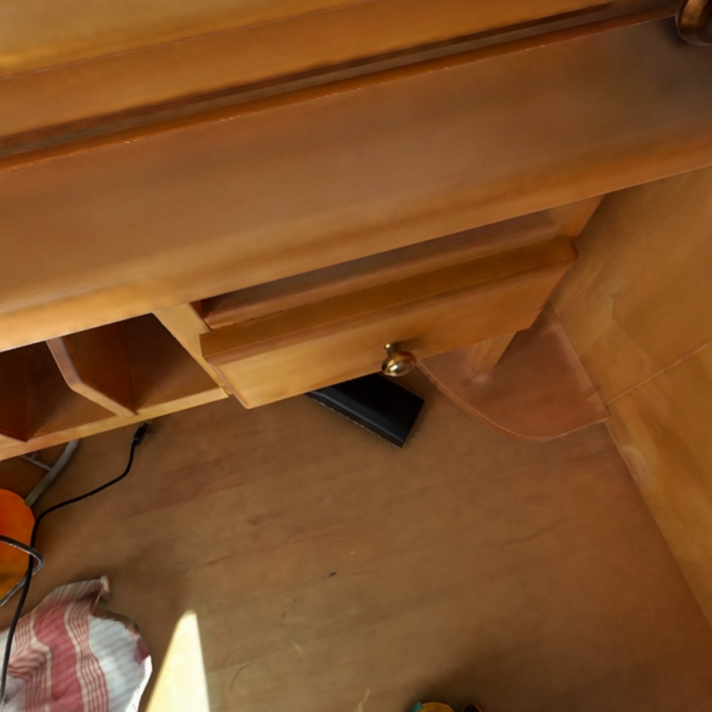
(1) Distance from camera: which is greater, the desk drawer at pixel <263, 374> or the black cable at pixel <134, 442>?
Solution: The black cable
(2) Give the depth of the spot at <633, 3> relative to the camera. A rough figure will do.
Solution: Around 4 inches
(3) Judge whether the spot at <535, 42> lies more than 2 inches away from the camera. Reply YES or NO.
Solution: YES
